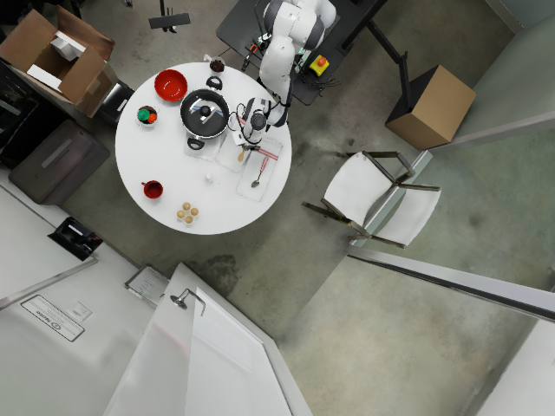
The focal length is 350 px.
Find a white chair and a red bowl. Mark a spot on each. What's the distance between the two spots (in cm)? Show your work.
White chair: at (367, 186), depth ≈ 239.5 cm
Red bowl: at (170, 81), depth ≈ 181.1 cm
Gap in the image plane ≈ 126.5 cm
Depth gap = 239.5 - 181.1 = 58.4 cm
Distance = sqrt(gap in the image plane^2 + depth gap^2) = sqrt(126.5^2 + 58.4^2) = 139.3 cm
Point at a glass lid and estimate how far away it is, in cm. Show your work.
Pixel: (211, 113)
Opposite edges: (186, 94), (222, 130)
Size in pixels = sqrt((222 - 186)^2 + (130 - 94)^2) = 51 px
Actual size ≈ 24.4 cm
Distance = focal length * actual size / size in pixels = 350 * 24.4 / 51 = 167.5 cm
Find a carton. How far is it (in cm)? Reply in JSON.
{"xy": [61, 61], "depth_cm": 184.2}
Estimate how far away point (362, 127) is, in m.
2.776
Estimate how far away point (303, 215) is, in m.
2.678
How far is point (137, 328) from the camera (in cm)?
155.4
